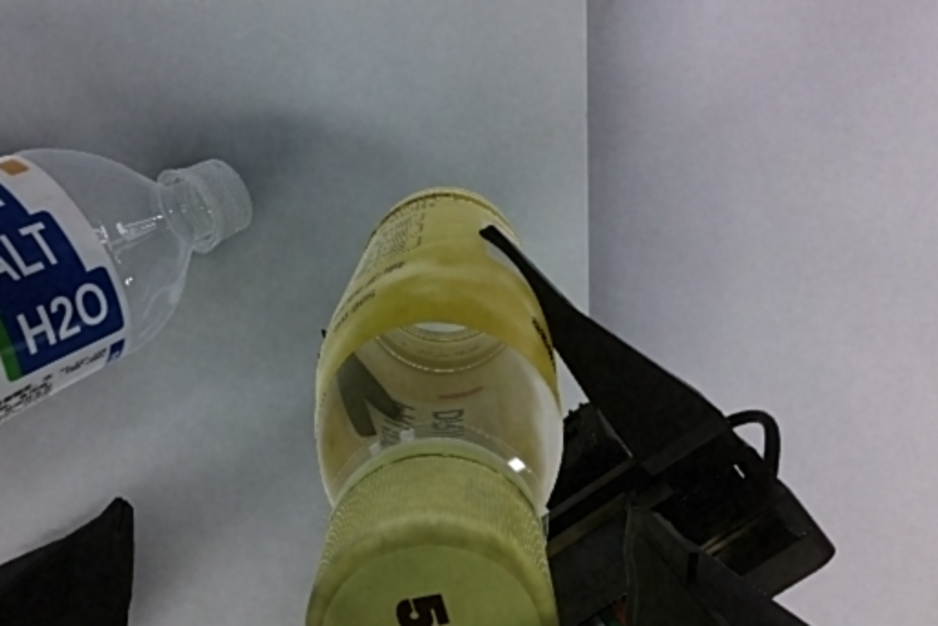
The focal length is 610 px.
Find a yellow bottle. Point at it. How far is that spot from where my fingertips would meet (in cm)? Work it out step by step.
Where the fingertips would meet: pixel (386, 581), depth ≈ 7.3 cm
Yellow bottle: pixel (483, 390), depth ≈ 10.0 cm
Forward = object depth − fingertip depth = 10.0 − 7.3 = 2.7 cm
Right of the fingertips ≈ 1.3 cm
Down from the fingertips ≈ -1.6 cm
Distance = √(forward² + right² + down²) = √(2.7² + 1.3² + (-1.6)²) = 3.4 cm
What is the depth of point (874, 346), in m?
0.513
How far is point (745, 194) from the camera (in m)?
0.538
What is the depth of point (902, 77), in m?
0.450
